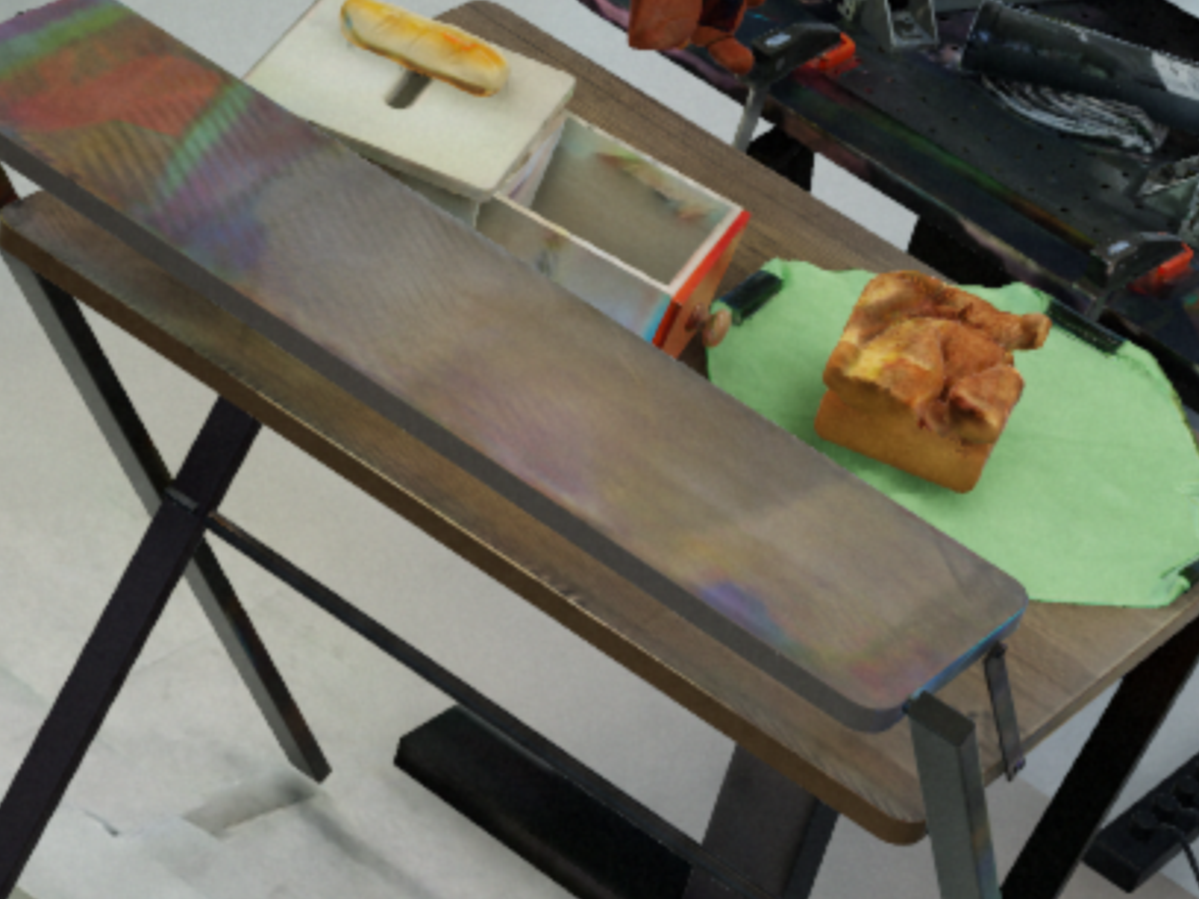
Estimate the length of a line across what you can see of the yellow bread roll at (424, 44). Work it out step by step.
Physical size ~ 10.0 cm
Endpoints: (341, 10), (507, 78)
Apparent size = sqrt((507 - 341)**2 + (78 - 10)**2) = 179 px
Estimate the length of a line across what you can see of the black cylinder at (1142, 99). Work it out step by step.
Physical size ~ 6.8 cm
Endpoints: (1129, 149), (1157, 49)
Apparent size = sqrt((1157 - 1129)**2 + (149 - 49)**2) = 104 px
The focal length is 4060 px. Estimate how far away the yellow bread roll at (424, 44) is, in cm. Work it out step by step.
Depth = focal length * physical size / apparent size = 4060 * 10.0 / 179 = 226.8 cm
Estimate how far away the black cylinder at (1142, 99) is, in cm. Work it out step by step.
Depth = focal length * physical size / apparent size = 4060 * 6.8 / 104 = 265.5 cm
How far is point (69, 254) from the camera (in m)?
2.200
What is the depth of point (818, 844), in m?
2.886
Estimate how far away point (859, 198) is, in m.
3.938
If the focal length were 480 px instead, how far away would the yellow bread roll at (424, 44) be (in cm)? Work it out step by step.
Depth = focal length * physical size / apparent size = 480 * 10.0 / 179 = 26.8 cm
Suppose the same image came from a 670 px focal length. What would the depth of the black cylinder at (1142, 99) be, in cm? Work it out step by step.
Depth = focal length * physical size / apparent size = 670 * 6.8 / 104 = 43.8 cm
